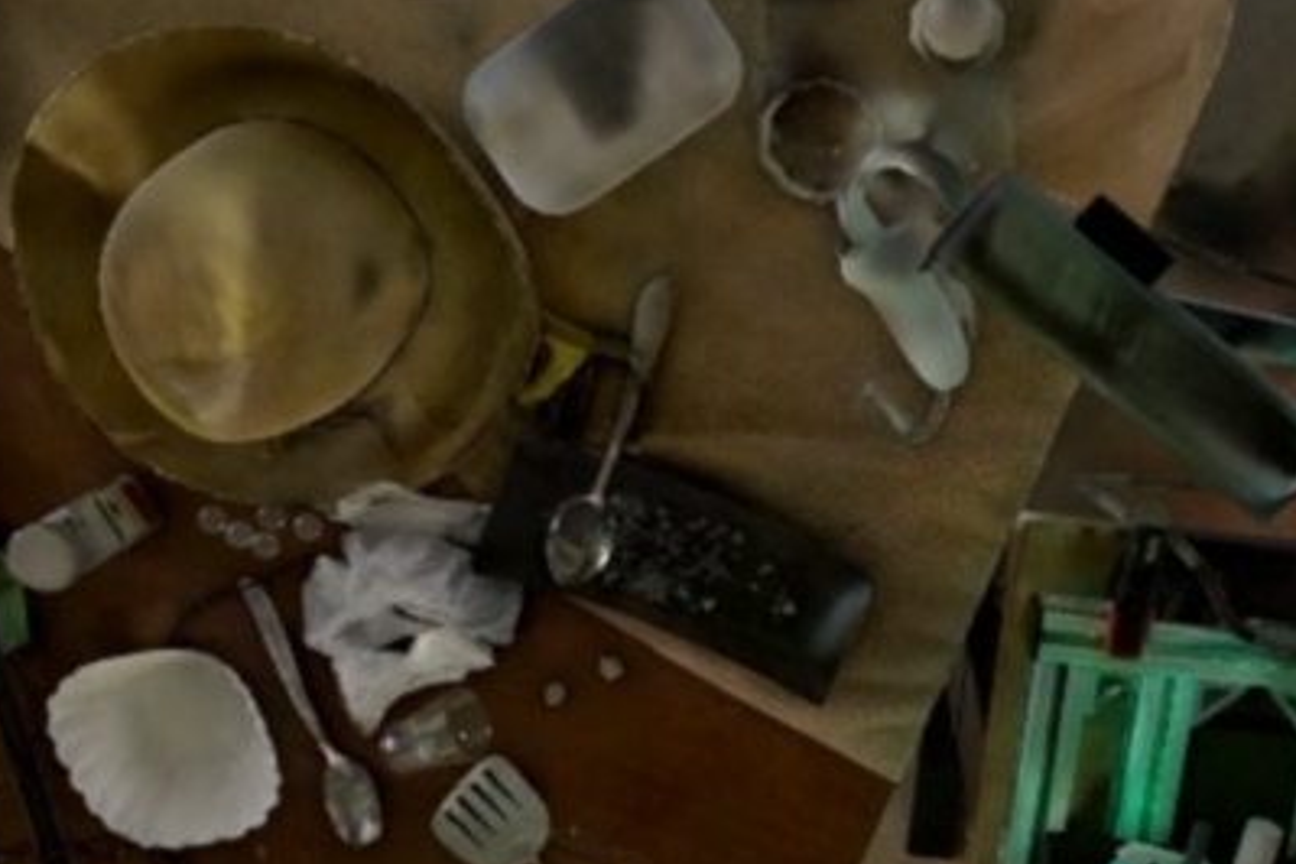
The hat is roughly 33.2 centimetres across.
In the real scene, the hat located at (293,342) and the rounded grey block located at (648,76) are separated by 25.4 centimetres, point to point.
